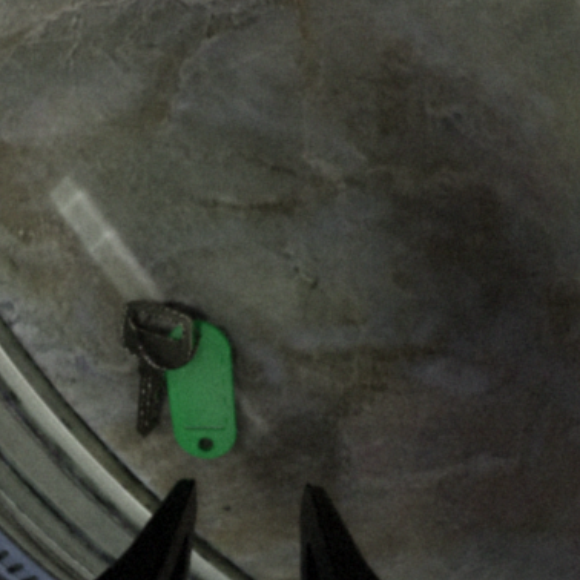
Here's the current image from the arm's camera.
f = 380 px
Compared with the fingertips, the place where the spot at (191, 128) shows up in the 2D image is higher.
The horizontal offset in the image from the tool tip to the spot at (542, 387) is 4.7 inches to the right.
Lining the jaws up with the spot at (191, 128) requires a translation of 0.8 inches to the left and 3.7 inches up.
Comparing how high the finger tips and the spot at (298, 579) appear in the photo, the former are higher.
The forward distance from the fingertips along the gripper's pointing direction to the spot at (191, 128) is 2.2 inches.
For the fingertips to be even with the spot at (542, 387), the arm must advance 1.5 inches.
